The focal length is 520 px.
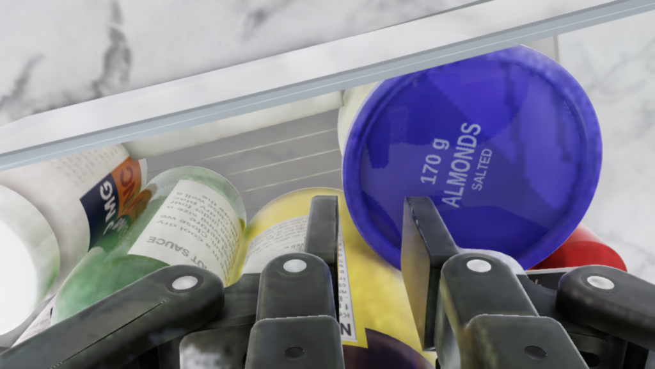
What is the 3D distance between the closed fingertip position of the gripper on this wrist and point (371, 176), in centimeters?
4.3

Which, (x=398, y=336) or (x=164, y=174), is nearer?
(x=398, y=336)

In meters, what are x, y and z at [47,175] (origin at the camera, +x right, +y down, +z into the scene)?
(-0.090, -0.003, 0.166)

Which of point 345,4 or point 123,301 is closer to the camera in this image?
point 123,301

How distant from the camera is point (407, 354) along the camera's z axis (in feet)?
0.46

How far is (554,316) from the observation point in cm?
8.5

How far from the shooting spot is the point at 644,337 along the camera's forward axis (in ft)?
0.25

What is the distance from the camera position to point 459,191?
17.9cm

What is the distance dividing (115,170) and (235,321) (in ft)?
0.46

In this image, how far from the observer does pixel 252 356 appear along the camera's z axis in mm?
61

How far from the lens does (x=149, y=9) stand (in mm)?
222

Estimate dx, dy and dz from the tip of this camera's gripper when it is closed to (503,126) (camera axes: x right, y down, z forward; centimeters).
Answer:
(4.8, -3.1, 3.4)

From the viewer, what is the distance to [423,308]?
105 millimetres

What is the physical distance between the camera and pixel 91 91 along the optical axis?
0.764 feet

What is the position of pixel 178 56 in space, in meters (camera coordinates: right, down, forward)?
(-0.066, -0.057, 0.229)

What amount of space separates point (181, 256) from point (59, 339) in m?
0.10

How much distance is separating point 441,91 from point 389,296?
68mm

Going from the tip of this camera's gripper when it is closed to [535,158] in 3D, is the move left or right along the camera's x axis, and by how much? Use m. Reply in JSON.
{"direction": "right", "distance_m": 0.060}

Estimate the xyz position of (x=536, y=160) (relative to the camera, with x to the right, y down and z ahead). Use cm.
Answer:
(7.1, -0.8, 17.5)

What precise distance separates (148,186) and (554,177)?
0.16 meters

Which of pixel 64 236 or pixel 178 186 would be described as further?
pixel 178 186

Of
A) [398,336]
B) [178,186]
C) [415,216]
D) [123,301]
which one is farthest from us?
[178,186]

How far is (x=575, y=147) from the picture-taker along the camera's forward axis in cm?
17.3

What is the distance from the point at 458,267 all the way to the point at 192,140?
155 mm

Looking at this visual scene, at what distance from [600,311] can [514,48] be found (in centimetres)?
10.1

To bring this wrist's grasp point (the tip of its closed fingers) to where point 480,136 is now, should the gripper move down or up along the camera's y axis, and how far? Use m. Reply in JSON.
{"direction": "up", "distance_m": 0.028}

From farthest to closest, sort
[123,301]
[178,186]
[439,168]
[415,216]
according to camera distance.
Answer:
[178,186], [439,168], [415,216], [123,301]
